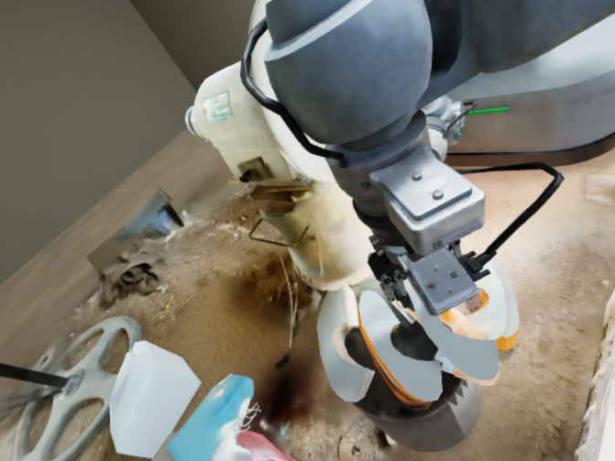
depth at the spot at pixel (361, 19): 116 mm
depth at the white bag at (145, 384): 660 mm
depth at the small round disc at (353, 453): 499 mm
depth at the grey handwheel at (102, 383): 895 mm
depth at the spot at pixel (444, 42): 160 mm
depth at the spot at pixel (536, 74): 541 mm
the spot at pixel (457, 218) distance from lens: 136 mm
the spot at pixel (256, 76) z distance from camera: 304 mm
